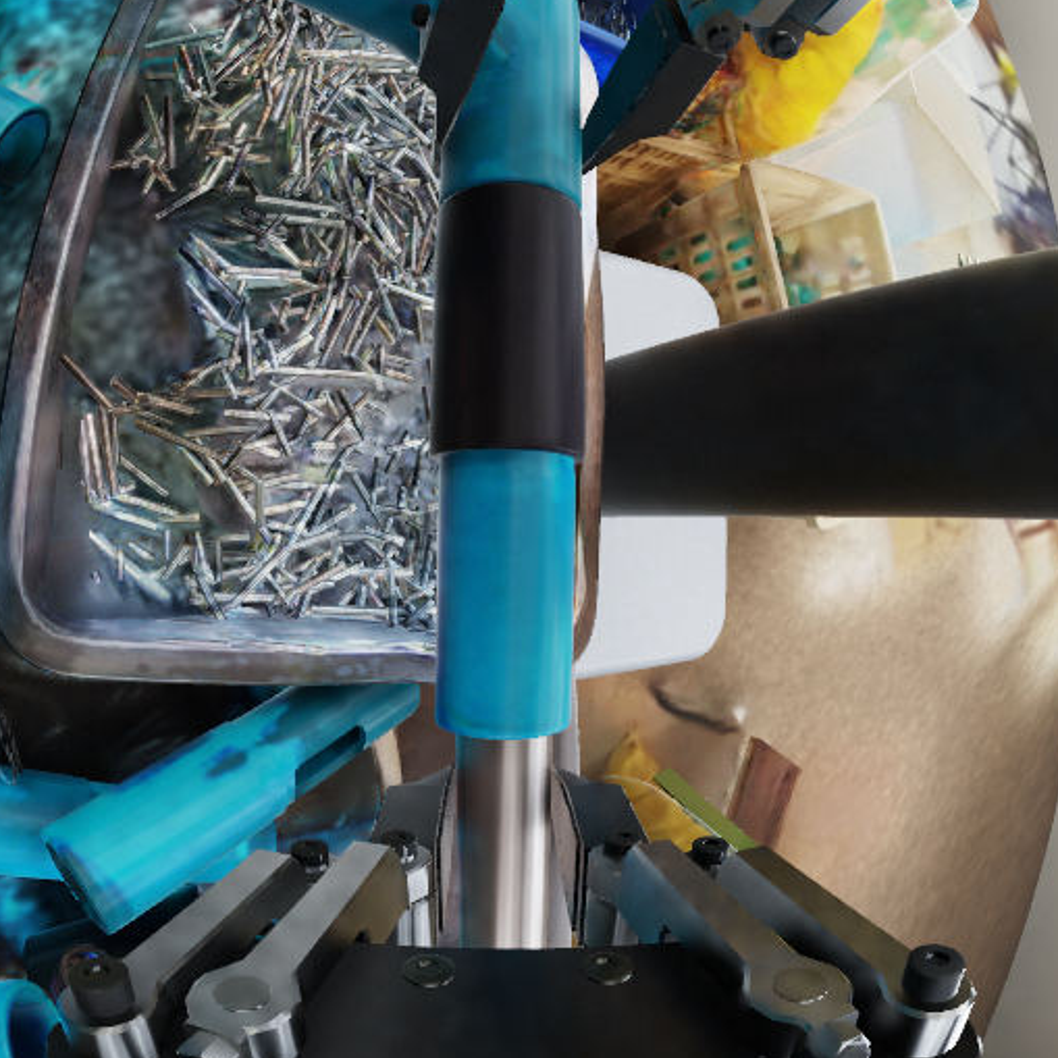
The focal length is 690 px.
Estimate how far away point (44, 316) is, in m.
0.138
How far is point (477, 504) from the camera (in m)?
0.136
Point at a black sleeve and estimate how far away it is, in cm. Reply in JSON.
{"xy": [487, 275], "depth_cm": 13.3}
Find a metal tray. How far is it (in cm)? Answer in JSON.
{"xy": [188, 664], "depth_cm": 16.0}
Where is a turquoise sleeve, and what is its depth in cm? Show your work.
Pixel: (526, 520)
Opposite edges: (503, 739), (507, 449)
Span in the image = sqrt((507 - 503)^2 + (739 - 449)^2) = 290 px
True span: about 5.8 cm
Distance = focal length * true span / span in the image = 690 * 5.8 / 290 = 13.8 cm
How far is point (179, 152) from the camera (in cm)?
16.5
